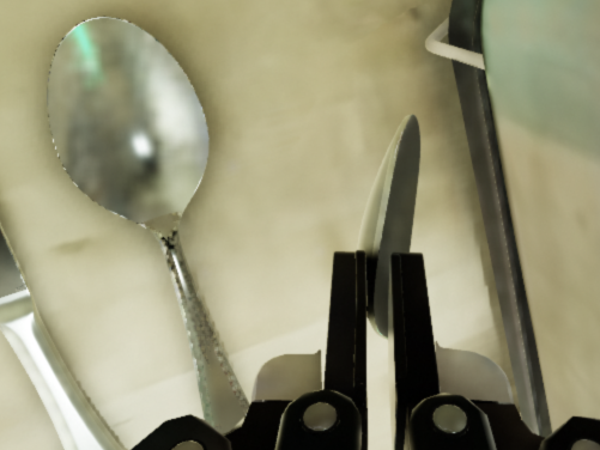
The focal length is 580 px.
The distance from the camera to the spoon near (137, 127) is 19.1 cm.
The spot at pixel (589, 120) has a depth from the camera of 13.1 cm.
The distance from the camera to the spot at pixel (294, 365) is 10.0 cm.
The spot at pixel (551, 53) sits 13.4 cm from the camera.
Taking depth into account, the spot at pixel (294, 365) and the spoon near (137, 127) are 11.8 cm apart.
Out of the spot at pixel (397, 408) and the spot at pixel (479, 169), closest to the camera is the spot at pixel (397, 408).
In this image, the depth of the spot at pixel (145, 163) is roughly 19.9 cm.
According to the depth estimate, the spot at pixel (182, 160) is 19.9 cm from the camera.
